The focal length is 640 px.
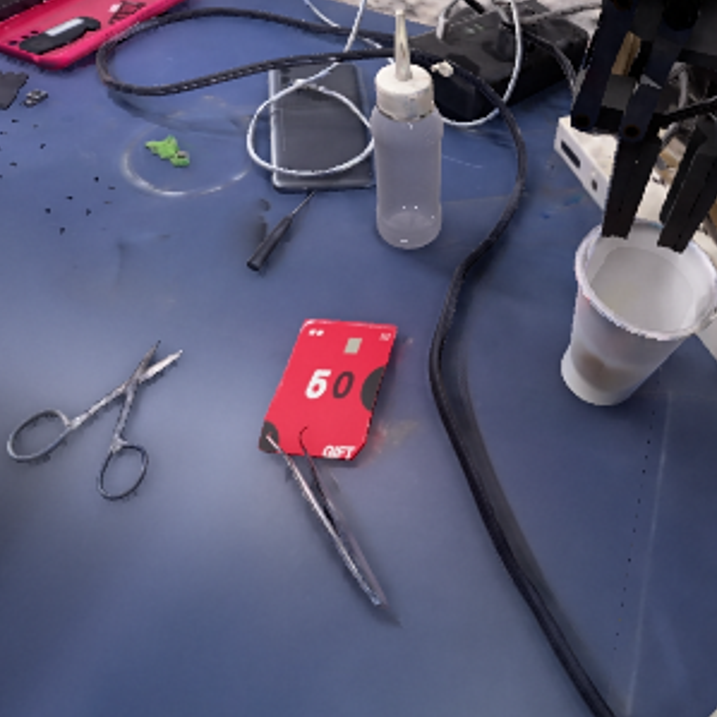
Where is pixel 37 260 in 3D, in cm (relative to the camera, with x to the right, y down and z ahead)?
(-18.4, -6.5, 44.0)

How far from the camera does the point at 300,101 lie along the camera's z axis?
51.0cm

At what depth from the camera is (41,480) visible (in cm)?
36.0

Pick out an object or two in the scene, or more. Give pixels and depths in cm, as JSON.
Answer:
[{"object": "black cable", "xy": [483, 497], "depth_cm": 32.4}, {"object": "white disposable cup", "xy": [624, 344], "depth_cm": 29.3}, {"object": "gray phone", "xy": [296, 137], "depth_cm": 48.5}]

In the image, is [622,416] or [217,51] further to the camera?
[217,51]

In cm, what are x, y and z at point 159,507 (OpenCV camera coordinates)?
(-8.6, 6.5, 34.7)

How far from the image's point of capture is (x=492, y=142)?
19.10 inches

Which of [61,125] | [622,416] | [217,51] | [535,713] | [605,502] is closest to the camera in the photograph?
[535,713]

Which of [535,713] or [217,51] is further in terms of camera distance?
[217,51]

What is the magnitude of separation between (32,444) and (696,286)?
34.1cm

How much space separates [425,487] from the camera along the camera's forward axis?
338 mm

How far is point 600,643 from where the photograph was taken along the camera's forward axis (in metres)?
0.291

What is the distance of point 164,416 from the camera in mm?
374

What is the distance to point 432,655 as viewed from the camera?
29.8 centimetres

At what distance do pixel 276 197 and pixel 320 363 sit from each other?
0.145 metres

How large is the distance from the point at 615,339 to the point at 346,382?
0.486 feet

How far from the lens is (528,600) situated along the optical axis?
0.967ft

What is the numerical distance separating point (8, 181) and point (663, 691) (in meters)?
0.489
